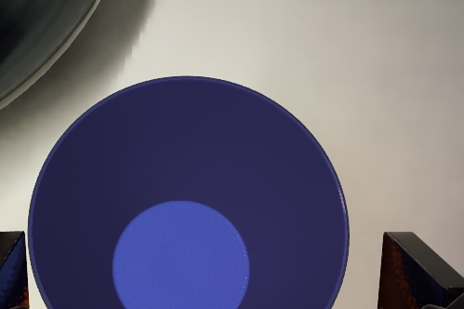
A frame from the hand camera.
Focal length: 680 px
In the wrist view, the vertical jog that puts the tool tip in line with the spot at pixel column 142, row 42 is 4.7 centimetres up.
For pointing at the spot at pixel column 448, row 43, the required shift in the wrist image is up.
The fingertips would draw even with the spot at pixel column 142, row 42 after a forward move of 12.1 centimetres.
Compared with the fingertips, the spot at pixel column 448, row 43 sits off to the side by 10.8 centimetres right.
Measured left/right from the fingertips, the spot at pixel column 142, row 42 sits 1.9 centimetres left.
